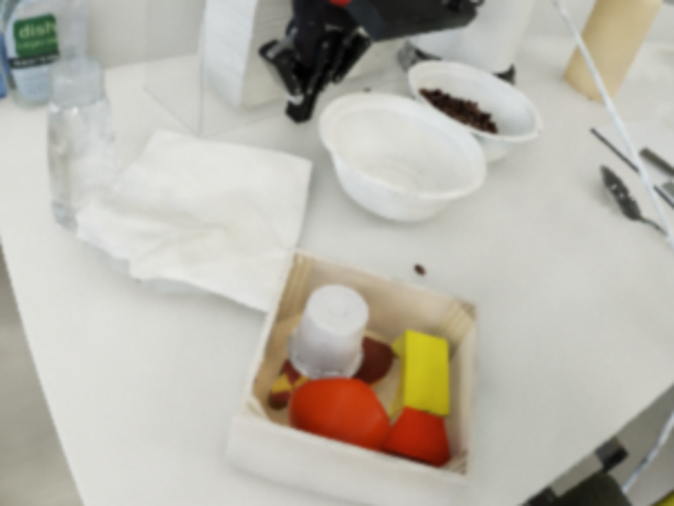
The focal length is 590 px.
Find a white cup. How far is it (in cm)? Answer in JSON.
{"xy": [335, 328], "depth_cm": 33.9}
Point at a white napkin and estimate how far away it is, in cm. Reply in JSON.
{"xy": [166, 226], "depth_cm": 39.9}
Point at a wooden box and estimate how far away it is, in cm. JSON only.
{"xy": [407, 480], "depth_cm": 29.9}
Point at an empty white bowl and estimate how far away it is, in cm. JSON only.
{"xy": [416, 163], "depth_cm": 54.7}
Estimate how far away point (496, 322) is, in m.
0.441
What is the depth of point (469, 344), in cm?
35.3
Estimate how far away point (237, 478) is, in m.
0.339
